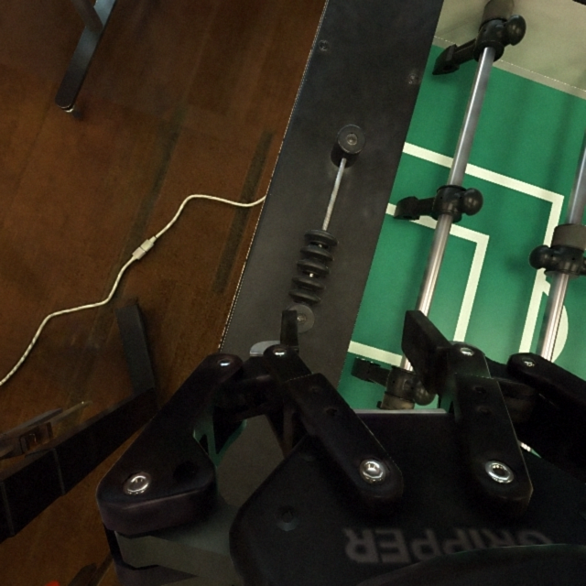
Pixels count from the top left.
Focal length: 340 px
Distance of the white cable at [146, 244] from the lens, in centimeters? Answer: 112.9 cm from the camera.
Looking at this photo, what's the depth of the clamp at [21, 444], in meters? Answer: Depth: 0.360 m.
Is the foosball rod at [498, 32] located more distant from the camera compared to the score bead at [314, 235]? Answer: Yes
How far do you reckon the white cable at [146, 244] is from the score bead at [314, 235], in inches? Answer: Straight line: 38.4 in.
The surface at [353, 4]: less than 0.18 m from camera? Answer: No
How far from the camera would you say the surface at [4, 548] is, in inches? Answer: Close to 41.1 in.
